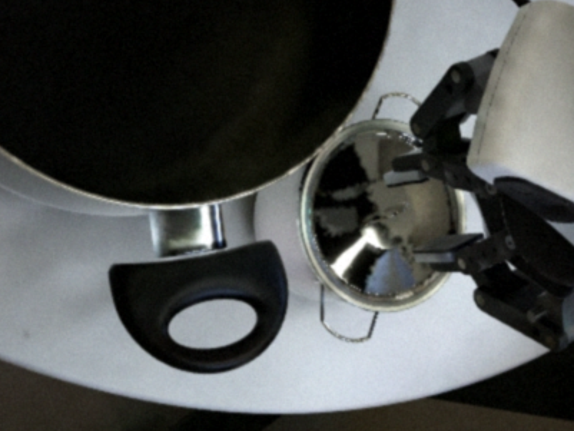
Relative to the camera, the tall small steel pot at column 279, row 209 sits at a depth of 634mm.
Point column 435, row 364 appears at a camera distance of 712mm.
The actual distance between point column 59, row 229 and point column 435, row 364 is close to 238mm.
